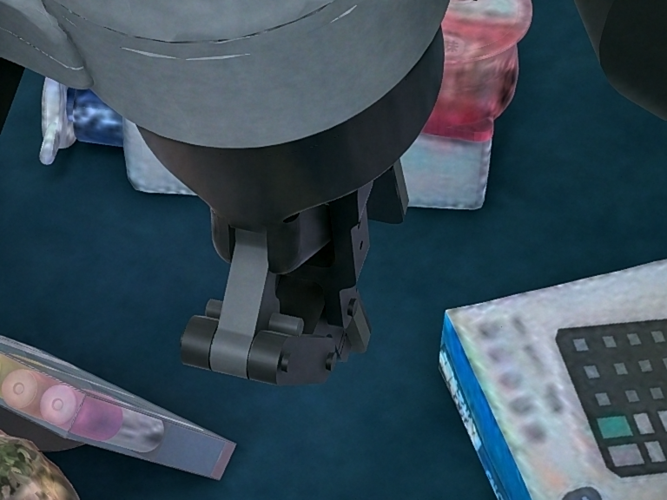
Between the surface at 548,459 and the surface at 516,157, the more distant from the lens is the surface at 516,157.
From the lens, the surface at 69,16 is about 37.7 cm away.
The surface at 530,481 has a depth from the camera of 70.2 cm.
Of the surface at 665,193 and the surface at 293,51, the camera is closer to the surface at 293,51.
In this image, the depth of the surface at 454,444 is roughly 75.8 cm.
